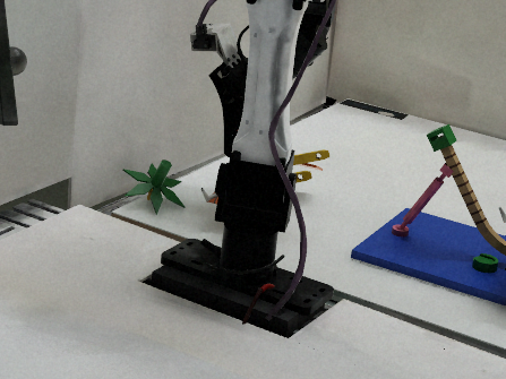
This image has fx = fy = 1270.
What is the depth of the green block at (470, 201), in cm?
161.2
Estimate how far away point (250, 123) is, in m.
1.423
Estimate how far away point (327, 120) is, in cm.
214.4
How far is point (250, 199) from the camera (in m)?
1.449
